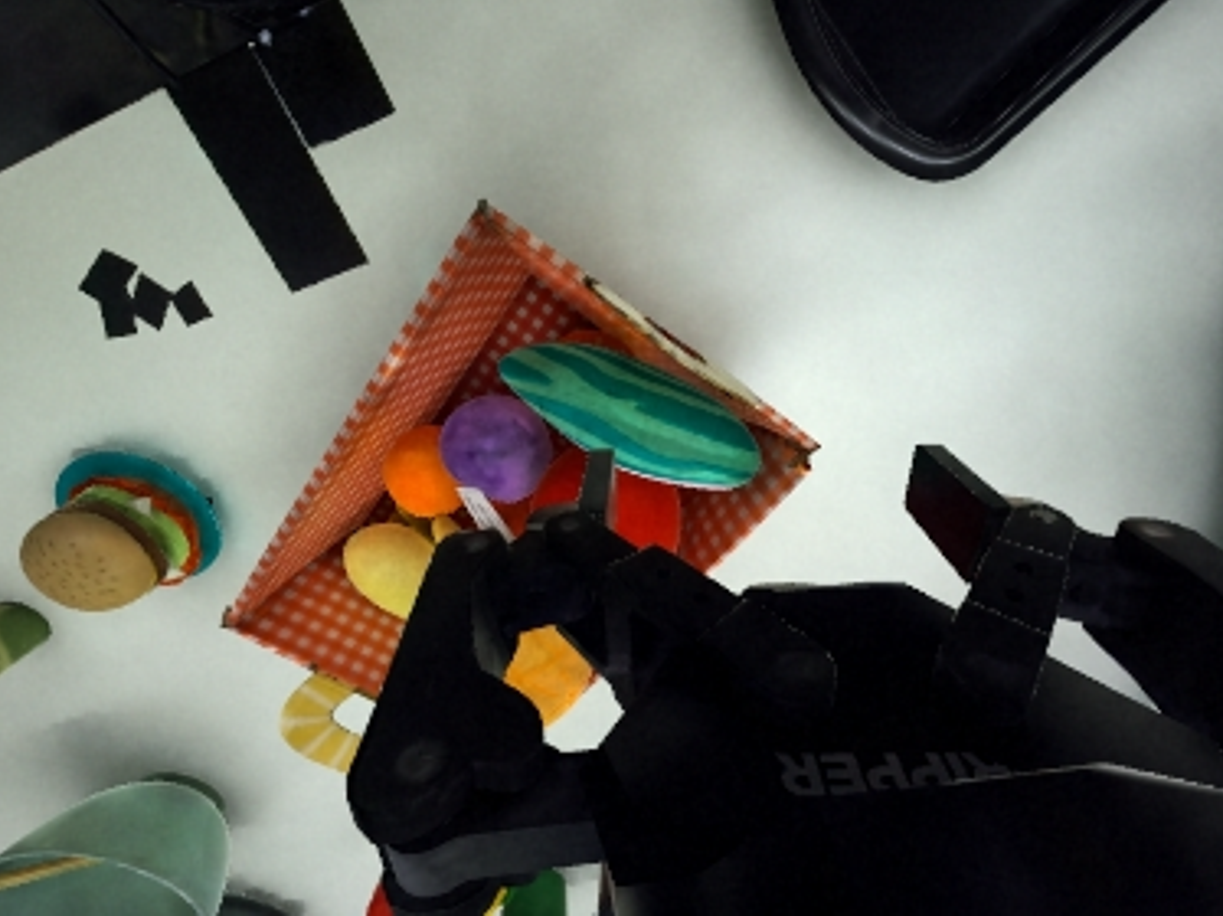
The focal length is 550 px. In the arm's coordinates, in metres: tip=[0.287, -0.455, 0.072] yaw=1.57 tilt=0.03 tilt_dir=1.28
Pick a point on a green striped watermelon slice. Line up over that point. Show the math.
Green striped watermelon slice: at (645, 400)
Where the gripper would land: (719, 382)
Offset right in the picture ≈ -0.032 m
Offset up in the picture ≈ -0.005 m
Picture right, in the arm's axes = (cos(yaw), sin(yaw)) = (cos(1.57), sin(1.57)) = (0.001, 1.000)
Picture up, in the arm's axes = (-sin(yaw), cos(yaw)) = (-1.000, 0.001)
Move = offset right × picture right + offset up × picture up = -0.032 × (0.001, 1.000) + (-0.005) × (-1.000, 0.001) = (0.005, -0.032) m
Target = tip + move = (0.287, -0.455) + (0.005, -0.032) = (0.292, -0.487) m
Distance to move = √(0.005² + (-0.032)²) = 0.032 m
Lined up before the move (within 0.02 m)? 0.032 ≥ 0.02, so no
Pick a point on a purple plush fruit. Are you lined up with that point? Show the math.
Purple plush fruit: at (475, 443)
Where the gripper would land: (719, 382)
Offset right in the picture ≈ -0.117 m
Offset up in the picture ≈ -0.036 m
Picture right, in the arm's axes = (cos(yaw), sin(yaw)) = (cos(1.57), sin(1.57)) = (0.001, 1.000)
Picture up, in the arm's axes = (-sin(yaw), cos(yaw)) = (-1.000, 0.001)
Move = offset right × picture right + offset up × picture up = -0.117 × (0.001, 1.000) + (-0.036) × (-1.000, 0.001) = (0.036, -0.117) m
Target = tip + move = (0.287, -0.455) + (0.036, -0.117) = (0.323, -0.572) m
Distance to move = √(0.036² + (-0.117)²) = 0.122 m
Lined up (within 0.02 m)? 0.122 ≥ 0.02, so no
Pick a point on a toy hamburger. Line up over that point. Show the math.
Toy hamburger: at (60, 551)
Where the gripper would land: (719, 382)
Offset right in the picture ≈ -0.355 m
Offset up in the picture ≈ -0.098 m
Picture right, in the arm's axes = (cos(yaw), sin(yaw)) = (cos(1.57), sin(1.57)) = (0.001, 1.000)
Picture up, in the arm's axes = (-sin(yaw), cos(yaw)) = (-1.000, 0.001)
Move = offset right × picture right + offset up × picture up = -0.355 × (0.001, 1.000) + (-0.098) × (-1.000, 0.001) = (0.098, -0.355) m
Target = tip + move = (0.287, -0.455) + (0.098, -0.355) = (0.385, -0.810) m
Distance to move = √(0.098² + (-0.355)²) = 0.368 m
Lined up before the move (within 0.02 m)? 0.368 ≥ 0.02, so no
